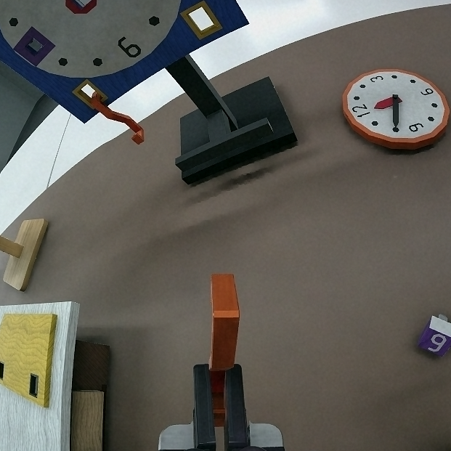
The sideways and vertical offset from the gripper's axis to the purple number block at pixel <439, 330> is 16.1 cm right and 1.6 cm down.
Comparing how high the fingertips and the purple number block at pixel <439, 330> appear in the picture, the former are lower.
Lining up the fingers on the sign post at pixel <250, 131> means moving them 4.3 cm right and 8.4 cm up.
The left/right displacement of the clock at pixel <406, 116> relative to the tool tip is 21.0 cm right.
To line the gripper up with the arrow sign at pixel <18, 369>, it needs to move 23.3 cm left.
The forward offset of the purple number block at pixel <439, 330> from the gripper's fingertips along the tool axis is 2.7 cm.
